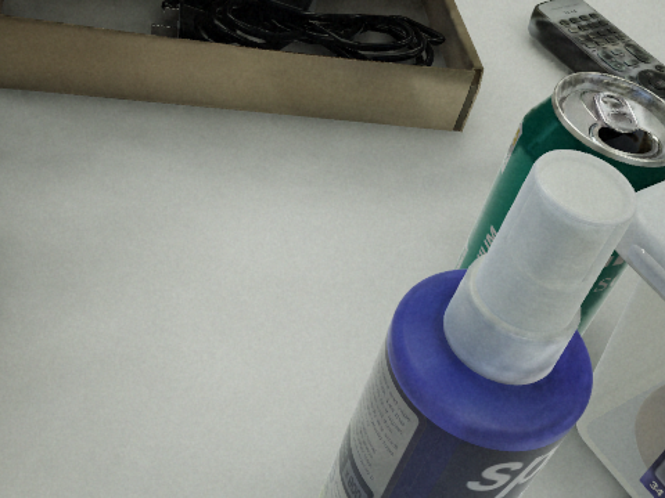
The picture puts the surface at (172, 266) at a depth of 38.5 cm.
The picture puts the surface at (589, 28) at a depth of 57.6 cm.
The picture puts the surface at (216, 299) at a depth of 37.7 cm.
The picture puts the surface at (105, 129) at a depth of 43.8 cm.
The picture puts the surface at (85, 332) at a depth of 35.1 cm.
